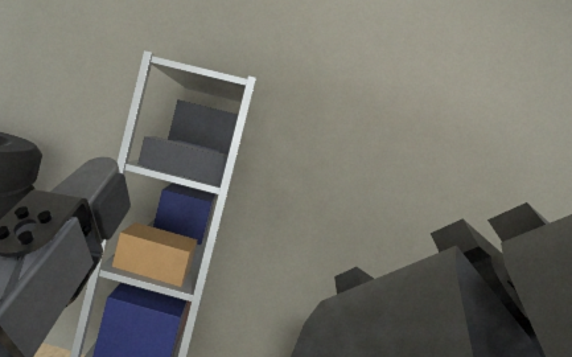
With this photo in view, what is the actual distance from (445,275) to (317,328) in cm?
1.8

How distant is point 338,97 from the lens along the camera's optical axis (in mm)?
1861

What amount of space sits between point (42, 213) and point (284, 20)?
6.316 feet

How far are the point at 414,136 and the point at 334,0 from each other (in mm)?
937

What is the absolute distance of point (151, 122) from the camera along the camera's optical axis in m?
1.742

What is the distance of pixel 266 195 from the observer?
1897mm

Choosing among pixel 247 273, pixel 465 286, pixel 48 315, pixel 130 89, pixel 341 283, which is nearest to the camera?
pixel 465 286

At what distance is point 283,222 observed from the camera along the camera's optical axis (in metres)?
1.935

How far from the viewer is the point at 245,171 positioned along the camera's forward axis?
1.859m

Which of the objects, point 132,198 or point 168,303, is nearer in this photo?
point 168,303

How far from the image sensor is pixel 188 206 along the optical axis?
5.293 ft

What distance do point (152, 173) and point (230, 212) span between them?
32.59 inches

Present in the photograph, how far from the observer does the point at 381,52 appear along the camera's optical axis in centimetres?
185.2

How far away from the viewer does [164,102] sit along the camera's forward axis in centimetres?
173.4

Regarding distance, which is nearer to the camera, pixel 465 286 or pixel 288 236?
pixel 465 286

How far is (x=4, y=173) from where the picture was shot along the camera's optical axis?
3.741ft

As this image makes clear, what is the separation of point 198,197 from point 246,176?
34.4 cm

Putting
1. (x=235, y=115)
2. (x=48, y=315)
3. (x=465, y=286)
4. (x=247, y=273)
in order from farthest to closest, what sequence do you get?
(x=247, y=273)
(x=235, y=115)
(x=48, y=315)
(x=465, y=286)

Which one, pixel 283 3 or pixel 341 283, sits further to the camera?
pixel 283 3

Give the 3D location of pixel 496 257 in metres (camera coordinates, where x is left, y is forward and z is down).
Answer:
(-0.029, 0.052, 0.010)

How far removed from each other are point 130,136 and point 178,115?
499mm

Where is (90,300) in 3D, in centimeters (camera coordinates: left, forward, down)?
(75.3, 112.9, 45.4)

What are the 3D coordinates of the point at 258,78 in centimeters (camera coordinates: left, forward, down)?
(18.5, 178.4, -61.7)
